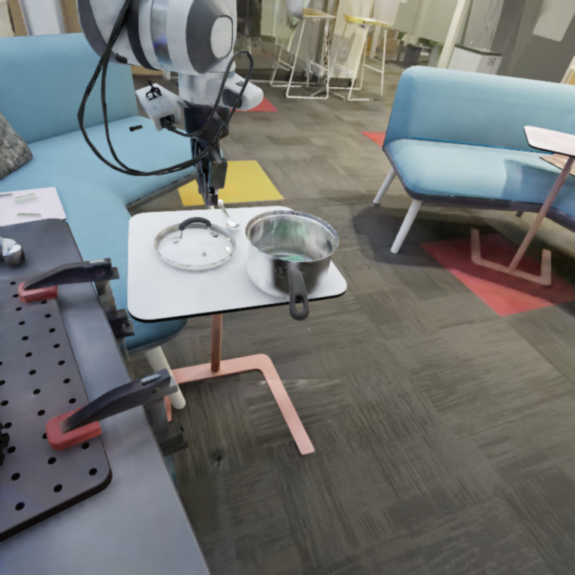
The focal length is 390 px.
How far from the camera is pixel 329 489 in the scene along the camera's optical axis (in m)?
1.083

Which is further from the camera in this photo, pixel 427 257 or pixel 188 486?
pixel 427 257

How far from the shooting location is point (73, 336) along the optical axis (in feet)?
1.428

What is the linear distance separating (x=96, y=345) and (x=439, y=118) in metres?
2.191

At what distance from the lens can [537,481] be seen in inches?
46.15

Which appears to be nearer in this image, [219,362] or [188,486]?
[188,486]

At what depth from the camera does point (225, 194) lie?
7.751ft

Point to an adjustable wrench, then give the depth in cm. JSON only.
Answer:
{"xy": [10, 249], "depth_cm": 50.8}

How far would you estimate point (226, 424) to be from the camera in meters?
1.196

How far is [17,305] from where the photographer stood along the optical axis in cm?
44.4

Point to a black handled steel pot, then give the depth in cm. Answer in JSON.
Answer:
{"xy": [310, 234], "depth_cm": 80.6}

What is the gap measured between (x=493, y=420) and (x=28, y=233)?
141.9 cm

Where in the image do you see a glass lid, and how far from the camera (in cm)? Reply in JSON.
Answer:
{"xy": [183, 244], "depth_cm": 78.3}

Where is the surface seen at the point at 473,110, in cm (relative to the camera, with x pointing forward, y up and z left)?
(208.1, 94.6, -99.4)

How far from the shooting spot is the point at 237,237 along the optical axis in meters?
0.877

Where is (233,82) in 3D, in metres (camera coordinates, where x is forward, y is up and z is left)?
(0.594, 0.312, 0.082)

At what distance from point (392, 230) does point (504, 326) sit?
2.679 feet

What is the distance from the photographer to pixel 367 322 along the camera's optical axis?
1.629 meters

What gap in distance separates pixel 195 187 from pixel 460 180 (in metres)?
1.487

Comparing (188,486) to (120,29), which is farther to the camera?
(188,486)
